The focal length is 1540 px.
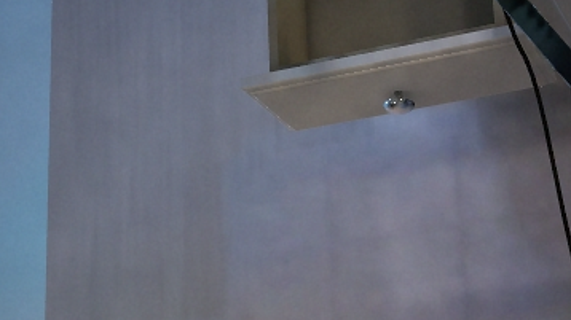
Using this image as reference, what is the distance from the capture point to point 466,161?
2520 millimetres

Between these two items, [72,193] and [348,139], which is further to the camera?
[72,193]

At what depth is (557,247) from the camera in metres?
2.414

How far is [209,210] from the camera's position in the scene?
8.789ft

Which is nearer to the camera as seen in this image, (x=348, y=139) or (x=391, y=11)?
(x=391, y=11)

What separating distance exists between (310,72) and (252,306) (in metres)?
0.966

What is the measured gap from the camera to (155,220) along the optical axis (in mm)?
2715

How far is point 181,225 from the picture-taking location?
2.692m

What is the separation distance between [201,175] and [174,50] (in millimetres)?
257

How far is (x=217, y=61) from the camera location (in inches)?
109.00

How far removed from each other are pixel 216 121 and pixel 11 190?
1.367ft

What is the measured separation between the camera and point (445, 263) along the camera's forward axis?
2.479 meters

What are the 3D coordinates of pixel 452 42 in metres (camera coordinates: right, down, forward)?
(0.177, -0.126, 1.633)

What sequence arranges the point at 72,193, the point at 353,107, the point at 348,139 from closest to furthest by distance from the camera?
the point at 353,107, the point at 348,139, the point at 72,193

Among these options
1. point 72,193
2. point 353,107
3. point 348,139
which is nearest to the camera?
point 353,107

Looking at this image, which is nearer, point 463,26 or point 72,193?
point 463,26

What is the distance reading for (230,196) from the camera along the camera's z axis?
267.2cm

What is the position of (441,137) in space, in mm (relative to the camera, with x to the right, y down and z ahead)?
(258, -37, 2551)

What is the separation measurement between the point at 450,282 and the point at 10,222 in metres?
0.852

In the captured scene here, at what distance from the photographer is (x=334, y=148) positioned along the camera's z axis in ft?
8.603

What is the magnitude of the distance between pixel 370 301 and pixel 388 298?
0.030 meters

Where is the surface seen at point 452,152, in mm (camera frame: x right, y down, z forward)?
(275, -13, 2535)

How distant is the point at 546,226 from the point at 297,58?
77.5 centimetres
